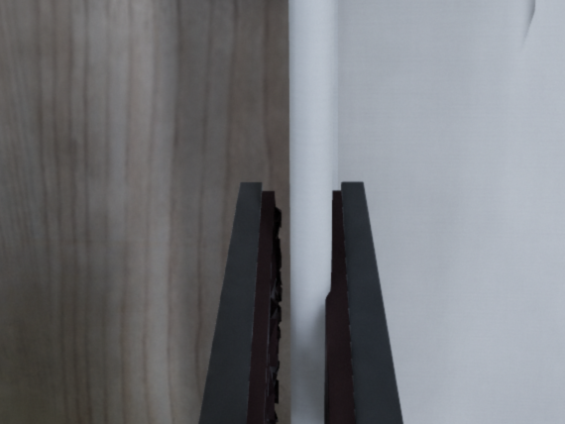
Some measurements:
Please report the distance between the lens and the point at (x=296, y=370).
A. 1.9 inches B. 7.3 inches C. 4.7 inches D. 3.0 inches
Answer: C
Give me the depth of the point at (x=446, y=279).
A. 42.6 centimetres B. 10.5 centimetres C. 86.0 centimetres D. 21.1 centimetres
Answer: D
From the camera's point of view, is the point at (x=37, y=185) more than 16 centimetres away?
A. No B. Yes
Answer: B
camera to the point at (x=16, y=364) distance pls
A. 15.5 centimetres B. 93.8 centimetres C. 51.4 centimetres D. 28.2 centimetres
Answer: D
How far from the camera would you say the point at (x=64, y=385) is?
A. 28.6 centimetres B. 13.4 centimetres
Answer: A
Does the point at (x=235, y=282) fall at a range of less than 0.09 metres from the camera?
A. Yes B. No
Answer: B
